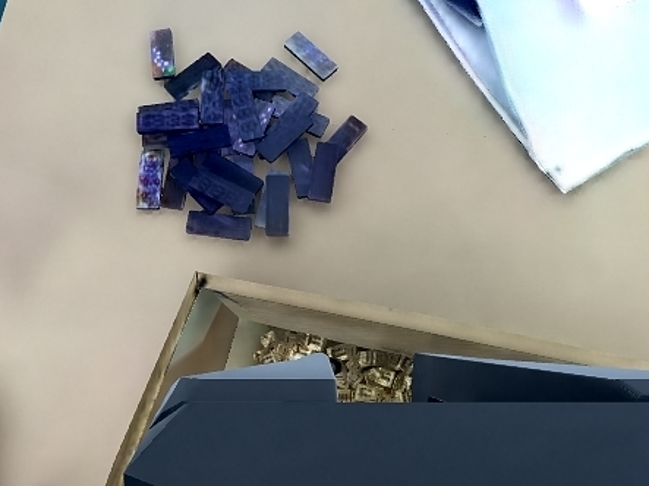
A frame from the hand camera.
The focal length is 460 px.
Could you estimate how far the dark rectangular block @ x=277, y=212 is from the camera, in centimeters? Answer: 19.6 cm.
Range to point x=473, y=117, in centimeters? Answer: 22.3 cm.
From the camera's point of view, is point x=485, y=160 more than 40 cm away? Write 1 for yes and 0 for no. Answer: 0
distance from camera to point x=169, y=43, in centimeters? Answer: 21.9 cm.
